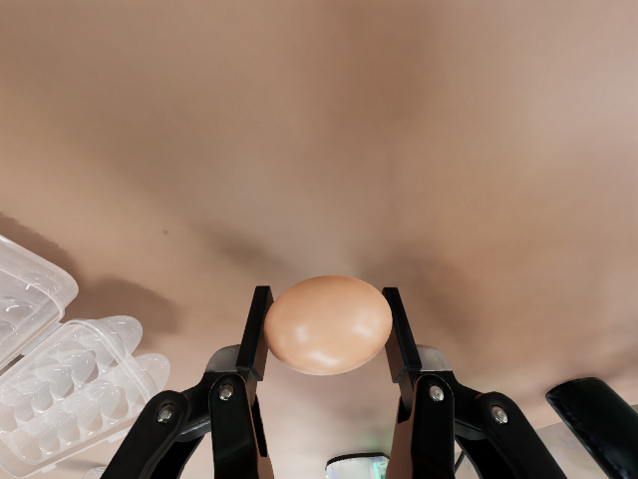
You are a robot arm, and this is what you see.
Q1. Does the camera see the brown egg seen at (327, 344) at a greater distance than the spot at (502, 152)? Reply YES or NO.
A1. NO.

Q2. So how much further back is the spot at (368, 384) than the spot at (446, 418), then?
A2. About 27.8 centimetres.

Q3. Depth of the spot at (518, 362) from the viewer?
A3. About 33.4 centimetres.

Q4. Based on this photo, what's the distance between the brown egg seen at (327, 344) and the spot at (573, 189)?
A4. About 24.0 centimetres.

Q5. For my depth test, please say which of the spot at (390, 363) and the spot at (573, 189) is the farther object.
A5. The spot at (573, 189).

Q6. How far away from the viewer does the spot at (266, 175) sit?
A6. About 15.6 centimetres.

